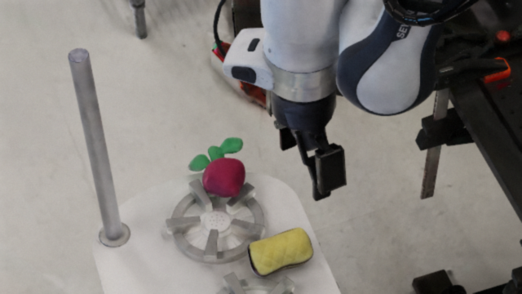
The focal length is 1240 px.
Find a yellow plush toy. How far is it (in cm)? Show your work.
Location: (280, 249)
Endpoints: (249, 262), (310, 242)
Size in pixels = √((310 - 249)² + (262 - 242)²) = 64 px
True size ≈ 8.7 cm
Distance = focal length · true size / size in pixels = 1240 · 8.7 / 64 = 168.6 cm
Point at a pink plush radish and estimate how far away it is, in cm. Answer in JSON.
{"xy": [222, 175], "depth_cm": 171.8}
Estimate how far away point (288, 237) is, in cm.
165.5
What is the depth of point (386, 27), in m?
1.190
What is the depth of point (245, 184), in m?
1.749
